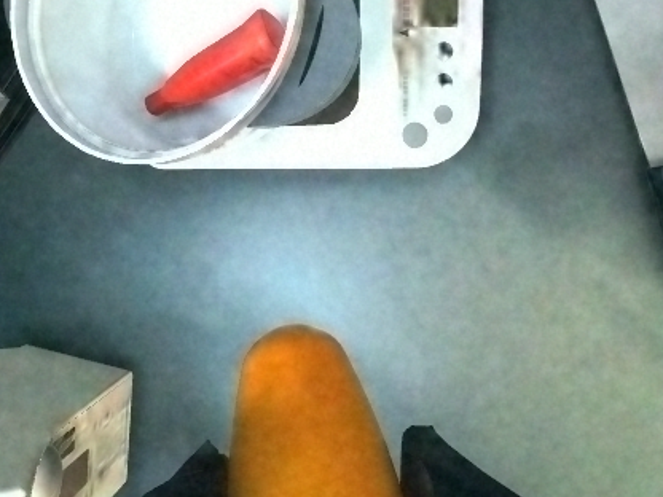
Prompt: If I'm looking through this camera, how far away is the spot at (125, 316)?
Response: Around 10.6 in

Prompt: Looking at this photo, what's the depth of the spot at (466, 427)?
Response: Around 9.5 in

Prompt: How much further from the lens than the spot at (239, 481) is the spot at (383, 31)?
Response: Around 4.1 in

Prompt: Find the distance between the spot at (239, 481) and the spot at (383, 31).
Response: Around 7.1 in

